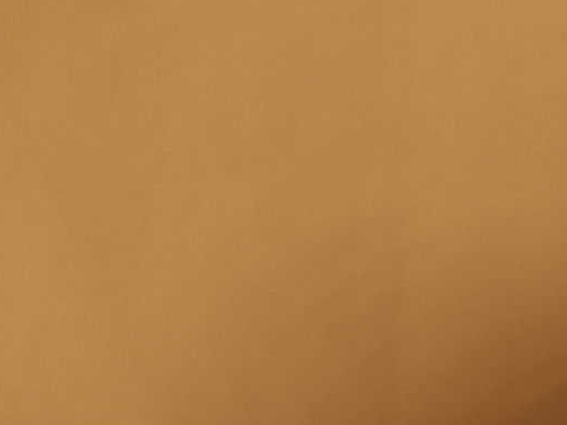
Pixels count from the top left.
Seen from the camera, the spot at (60, 400) lies at a depth of 0.10 meters.
The image puts the spot at (319, 189) at a depth of 0.09 meters.
A straight line from the spot at (150, 358) to the spot at (358, 344) would be 0.02 meters long.
